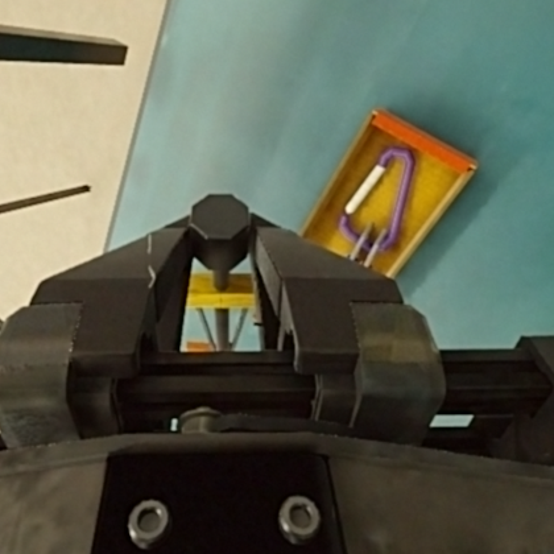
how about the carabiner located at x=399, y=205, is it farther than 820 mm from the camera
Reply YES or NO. NO
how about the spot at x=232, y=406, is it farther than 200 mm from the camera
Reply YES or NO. NO
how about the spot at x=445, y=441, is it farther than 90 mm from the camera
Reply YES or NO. YES
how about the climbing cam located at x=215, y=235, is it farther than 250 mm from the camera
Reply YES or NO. NO
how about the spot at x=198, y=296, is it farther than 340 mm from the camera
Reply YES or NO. NO
